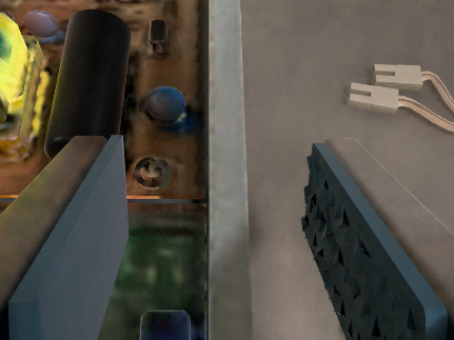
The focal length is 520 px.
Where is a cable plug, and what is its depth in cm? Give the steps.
Position in the image: (380, 95)
Endpoints: (347, 94), (397, 102)
Span in the image = √((397 - 347)² + (102 - 94)²) = 51 px
Actual span ≈ 1.4 cm
Depth = focal length · actual span / span in the image = 520 · 1.4 / 51 = 14.3 cm
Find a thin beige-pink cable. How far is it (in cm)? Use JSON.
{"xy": [402, 100], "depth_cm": 14.0}
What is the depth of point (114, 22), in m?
0.12
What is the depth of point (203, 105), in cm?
12.9
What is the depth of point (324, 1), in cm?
15.8
